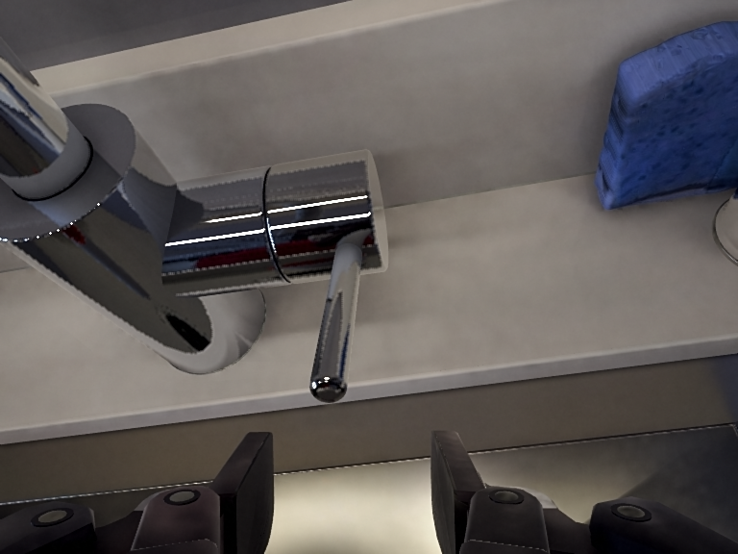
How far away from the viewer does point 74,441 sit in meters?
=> 0.278 meters
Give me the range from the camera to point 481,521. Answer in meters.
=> 0.081 meters
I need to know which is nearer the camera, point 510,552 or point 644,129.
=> Point 510,552
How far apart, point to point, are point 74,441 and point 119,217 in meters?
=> 0.179 meters
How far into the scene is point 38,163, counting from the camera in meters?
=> 0.145 meters
